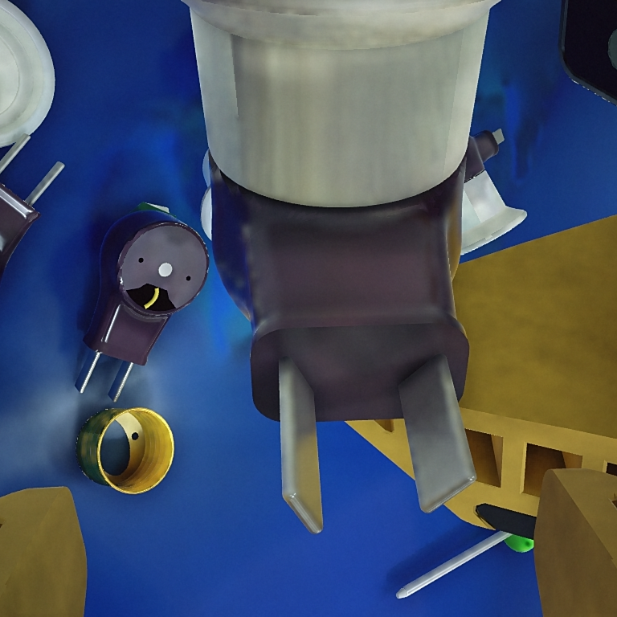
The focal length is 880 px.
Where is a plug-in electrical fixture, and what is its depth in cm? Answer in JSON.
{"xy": [348, 116], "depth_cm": 9.4}
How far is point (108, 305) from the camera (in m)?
0.297
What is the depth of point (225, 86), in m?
0.097
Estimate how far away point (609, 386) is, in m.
0.122
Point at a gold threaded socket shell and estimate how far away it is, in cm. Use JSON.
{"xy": [145, 467], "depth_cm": 31.8}
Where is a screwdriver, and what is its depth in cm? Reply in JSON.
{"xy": [441, 570], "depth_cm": 40.6}
